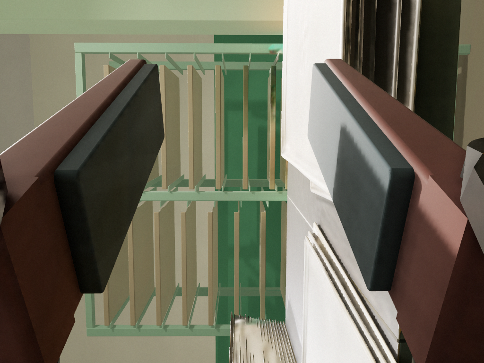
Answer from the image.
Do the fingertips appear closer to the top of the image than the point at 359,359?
Yep.
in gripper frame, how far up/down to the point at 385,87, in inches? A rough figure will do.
3 in down.
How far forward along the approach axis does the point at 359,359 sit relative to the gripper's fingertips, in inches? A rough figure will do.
8 in.
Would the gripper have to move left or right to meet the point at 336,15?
Right.
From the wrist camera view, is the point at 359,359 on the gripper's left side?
Nope.
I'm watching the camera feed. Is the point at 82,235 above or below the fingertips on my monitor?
Below.
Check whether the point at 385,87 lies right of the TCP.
Yep.
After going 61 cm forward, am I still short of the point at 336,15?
Nope.
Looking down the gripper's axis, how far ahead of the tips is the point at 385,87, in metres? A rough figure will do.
0.28 m.
